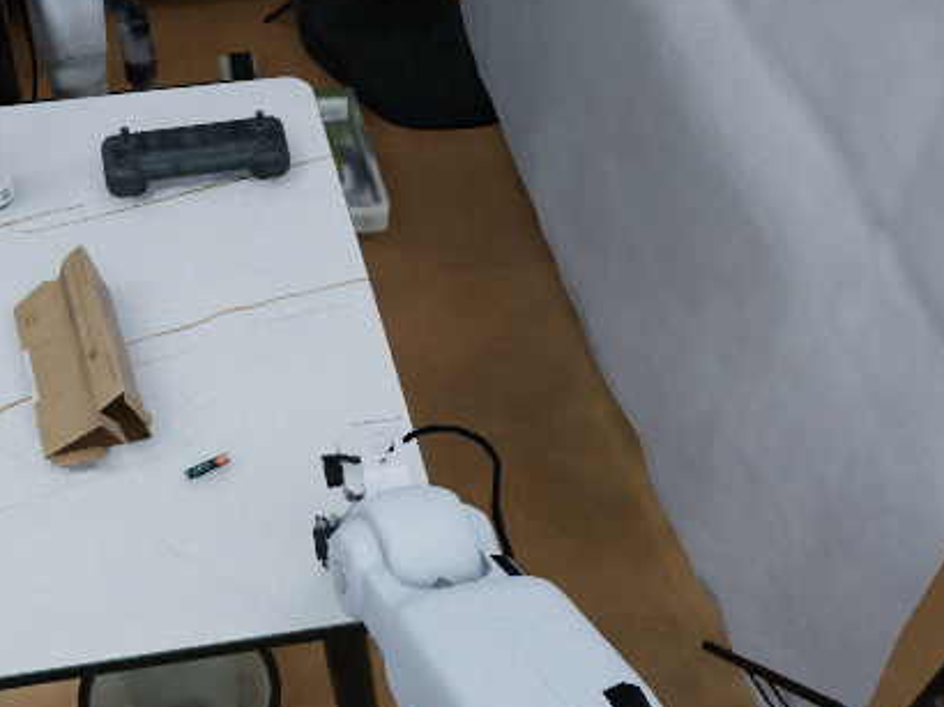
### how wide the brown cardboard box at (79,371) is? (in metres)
0.10 m.

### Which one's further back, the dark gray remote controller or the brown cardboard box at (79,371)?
The dark gray remote controller.

